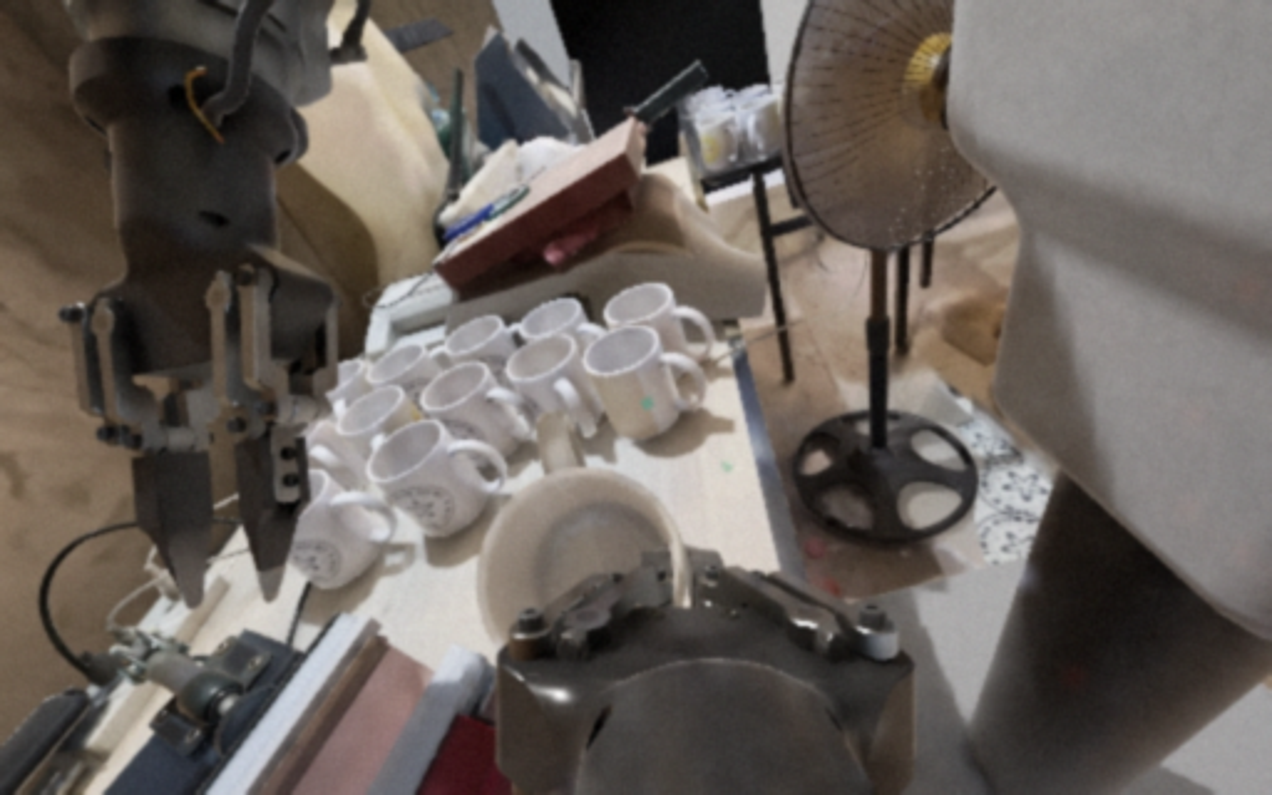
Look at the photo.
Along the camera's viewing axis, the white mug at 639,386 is 50 centimeters out.
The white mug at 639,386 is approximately 10 centimeters in width.
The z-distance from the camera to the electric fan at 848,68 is 53 centimeters.
